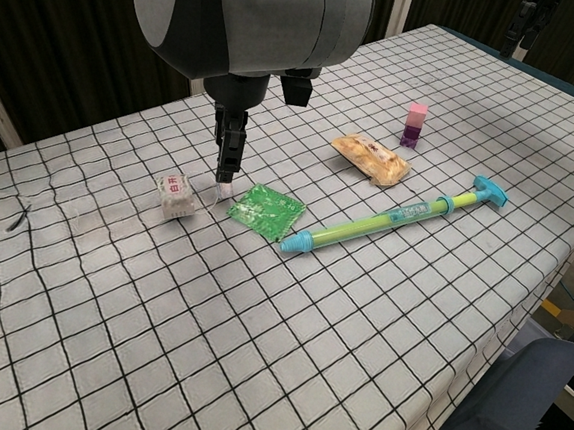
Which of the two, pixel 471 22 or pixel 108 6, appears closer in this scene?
pixel 108 6

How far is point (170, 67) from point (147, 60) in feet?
0.187

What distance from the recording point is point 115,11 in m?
0.824

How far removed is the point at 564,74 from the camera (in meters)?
1.311

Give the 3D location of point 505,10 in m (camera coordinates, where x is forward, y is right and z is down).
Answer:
(1.241, 0.726, -0.679)

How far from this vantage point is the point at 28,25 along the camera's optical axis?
795mm

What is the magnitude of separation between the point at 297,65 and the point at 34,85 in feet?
2.835

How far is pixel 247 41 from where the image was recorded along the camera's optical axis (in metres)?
0.247

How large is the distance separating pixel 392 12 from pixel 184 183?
3.350 feet

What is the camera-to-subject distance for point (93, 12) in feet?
2.671

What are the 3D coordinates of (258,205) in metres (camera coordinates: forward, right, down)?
(0.597, -0.046, -0.015)

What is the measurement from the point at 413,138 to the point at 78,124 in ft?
2.757

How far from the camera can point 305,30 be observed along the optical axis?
0.263m

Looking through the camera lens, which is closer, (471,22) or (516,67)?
(516,67)

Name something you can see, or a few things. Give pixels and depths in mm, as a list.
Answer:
- tan snack bag [394, 166]: 673 mm
- green packet [261, 206]: 597 mm
- clear plastic water bottle [183, 188]: 541 mm
- pink cube [416, 113]: 715 mm
- green tube toy [350, 228]: 557 mm

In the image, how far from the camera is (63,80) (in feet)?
2.939

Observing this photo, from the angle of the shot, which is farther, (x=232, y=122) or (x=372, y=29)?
(x=372, y=29)

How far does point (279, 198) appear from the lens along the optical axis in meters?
0.613
